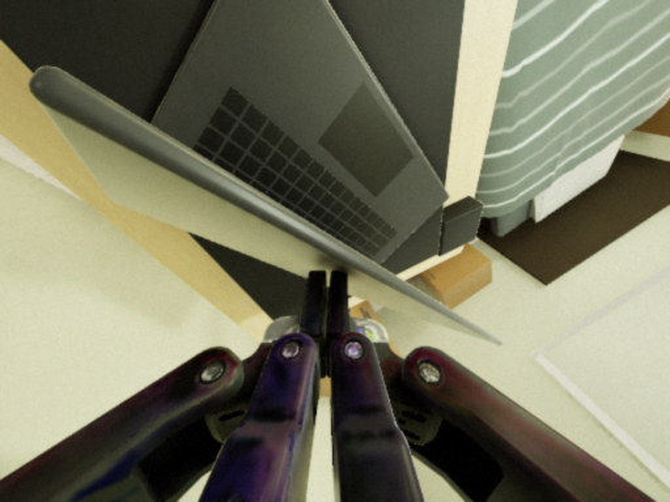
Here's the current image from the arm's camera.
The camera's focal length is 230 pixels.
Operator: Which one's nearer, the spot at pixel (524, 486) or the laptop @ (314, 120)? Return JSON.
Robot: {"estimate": "spot at pixel (524, 486)"}
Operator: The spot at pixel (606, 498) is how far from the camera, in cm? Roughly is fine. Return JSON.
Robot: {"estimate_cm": 4}
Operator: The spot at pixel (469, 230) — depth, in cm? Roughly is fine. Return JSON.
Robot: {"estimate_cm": 54}
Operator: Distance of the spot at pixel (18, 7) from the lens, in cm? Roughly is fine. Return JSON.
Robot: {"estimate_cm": 14}
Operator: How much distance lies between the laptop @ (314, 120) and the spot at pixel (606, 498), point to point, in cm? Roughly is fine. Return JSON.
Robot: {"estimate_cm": 26}
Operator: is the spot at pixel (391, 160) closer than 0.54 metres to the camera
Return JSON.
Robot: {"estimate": true}
